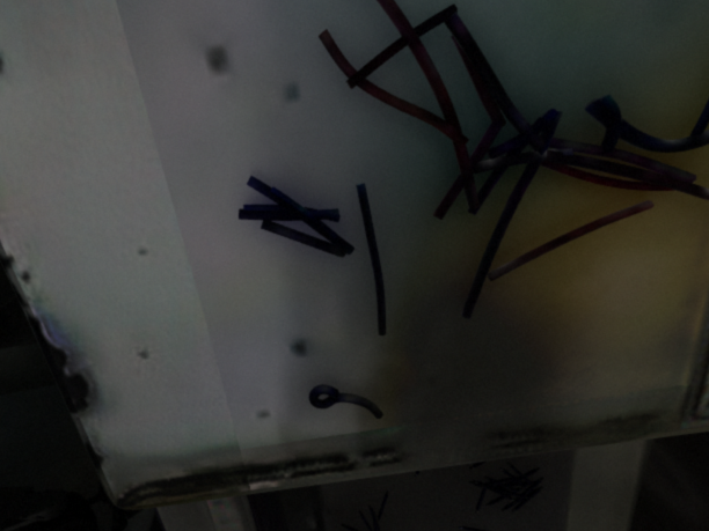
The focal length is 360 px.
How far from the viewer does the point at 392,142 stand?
8.2 cm

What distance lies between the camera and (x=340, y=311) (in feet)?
0.310

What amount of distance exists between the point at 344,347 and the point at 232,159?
0.056 meters

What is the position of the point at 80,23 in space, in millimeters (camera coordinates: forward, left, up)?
(58, 54, 48)

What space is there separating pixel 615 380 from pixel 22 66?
164mm

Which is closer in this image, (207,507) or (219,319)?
(219,319)

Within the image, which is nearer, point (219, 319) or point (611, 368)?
point (219, 319)

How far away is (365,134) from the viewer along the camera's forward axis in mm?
80

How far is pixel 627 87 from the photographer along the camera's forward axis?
9.0cm

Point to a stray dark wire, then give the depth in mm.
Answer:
(374, 248), 87 mm

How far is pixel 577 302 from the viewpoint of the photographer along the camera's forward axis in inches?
4.29

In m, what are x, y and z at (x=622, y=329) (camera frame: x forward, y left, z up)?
(0.115, -0.064, -0.016)

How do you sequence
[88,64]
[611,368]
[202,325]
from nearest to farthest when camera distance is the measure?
1. [88,64]
2. [202,325]
3. [611,368]

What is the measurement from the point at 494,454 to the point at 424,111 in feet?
0.335

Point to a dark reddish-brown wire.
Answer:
[394,10]

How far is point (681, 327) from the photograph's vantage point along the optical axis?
4.68 inches

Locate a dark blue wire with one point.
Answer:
(633, 134)

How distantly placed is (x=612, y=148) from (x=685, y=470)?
0.619 feet

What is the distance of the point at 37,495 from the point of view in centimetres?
35.1

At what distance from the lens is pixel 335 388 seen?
0.102 m
